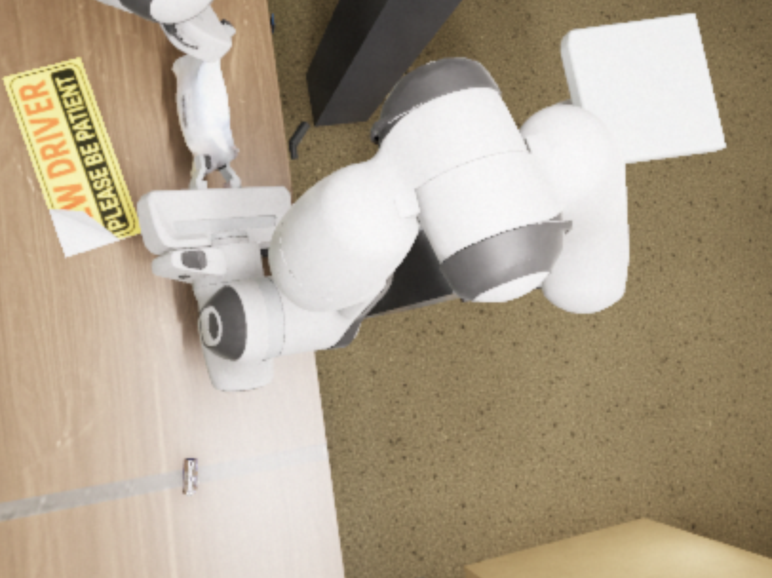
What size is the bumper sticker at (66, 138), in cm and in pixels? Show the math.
True size ≈ 24.7 cm
Edge pixels: (41, 68), (99, 231)
Apparent size = √((99 − 41)² + (231 − 68)²) = 173 px
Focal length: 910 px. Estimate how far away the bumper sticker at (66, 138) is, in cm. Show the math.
Depth = focal length × true size / apparent size = 910 × 24.7 / 173 = 129.9 cm
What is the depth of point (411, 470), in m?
2.22
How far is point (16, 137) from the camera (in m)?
1.25
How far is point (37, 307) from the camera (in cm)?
121.6
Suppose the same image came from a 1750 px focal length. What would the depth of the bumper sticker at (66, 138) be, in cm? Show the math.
Depth = focal length × true size / apparent size = 1750 × 24.7 / 173 = 249.9 cm
